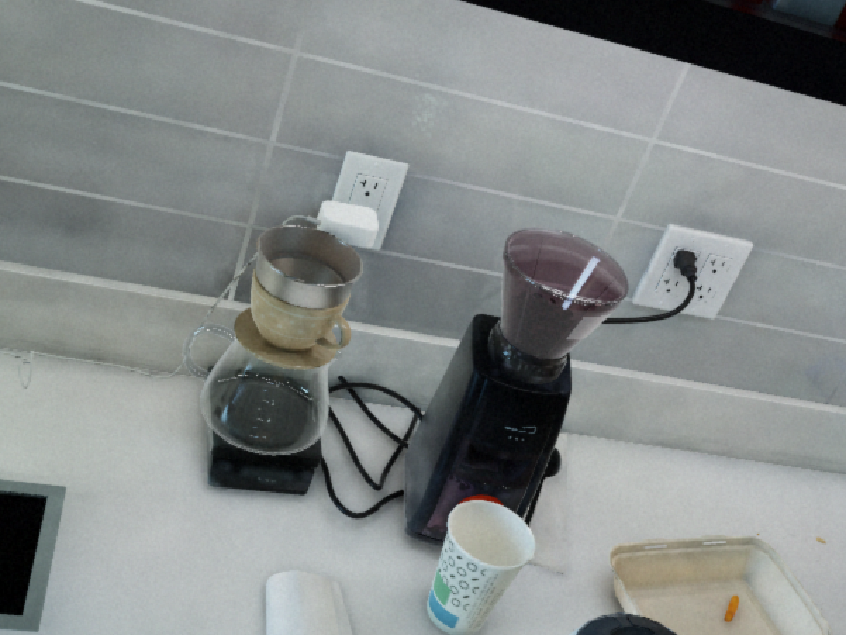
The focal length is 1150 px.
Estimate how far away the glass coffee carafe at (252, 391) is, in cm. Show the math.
True size ≈ 13.7 cm
Endpoints: (202, 381), (327, 408)
Apparent size = √((327 - 202)² + (408 - 381)²) = 128 px
Distance = focal length · true size / apparent size = 1150 · 13.7 / 128 = 123.1 cm
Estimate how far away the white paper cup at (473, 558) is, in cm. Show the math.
True size ≈ 13.4 cm
Endpoints: (430, 617), (510, 509)
Apparent size = √((510 - 430)² + (617 - 509)²) = 134 px
Distance = focal length · true size / apparent size = 1150 · 13.4 / 134 = 115.0 cm
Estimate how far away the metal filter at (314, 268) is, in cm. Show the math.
True size ≈ 10.0 cm
Endpoints: (257, 250), (354, 282)
Apparent size = √((354 - 257)² + (282 - 250)²) = 102 px
Distance = focal length · true size / apparent size = 1150 · 10.0 / 102 = 112.7 cm
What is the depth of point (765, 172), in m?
1.323
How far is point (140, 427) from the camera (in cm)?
123.3
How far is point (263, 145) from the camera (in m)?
1.197
